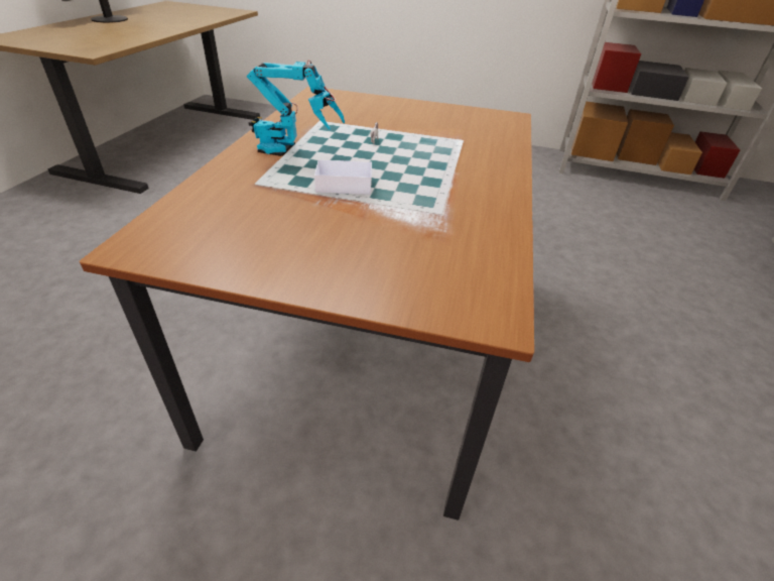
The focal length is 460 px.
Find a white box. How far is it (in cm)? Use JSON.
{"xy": [338, 179], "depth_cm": 117.8}
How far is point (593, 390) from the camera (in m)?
1.674
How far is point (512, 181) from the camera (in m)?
1.315
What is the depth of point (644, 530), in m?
1.297
